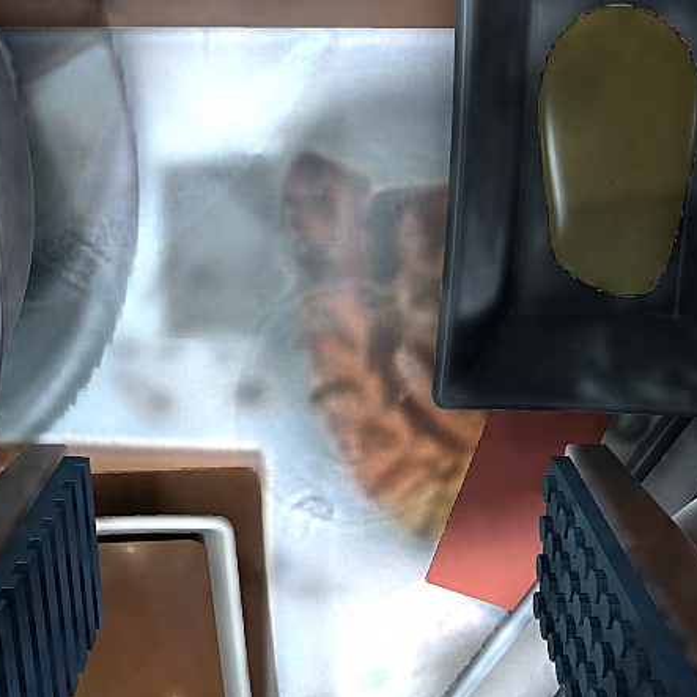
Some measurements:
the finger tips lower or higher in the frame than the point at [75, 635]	higher
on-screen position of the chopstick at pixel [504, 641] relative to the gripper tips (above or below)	below
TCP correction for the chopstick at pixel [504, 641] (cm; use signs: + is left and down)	[-4.4, +8.1]
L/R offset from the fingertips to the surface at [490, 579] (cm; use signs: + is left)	-4.0
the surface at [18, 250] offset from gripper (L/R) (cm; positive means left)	+5.8
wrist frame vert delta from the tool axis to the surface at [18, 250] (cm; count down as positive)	-1.8
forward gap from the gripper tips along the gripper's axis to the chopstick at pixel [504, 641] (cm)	9.2
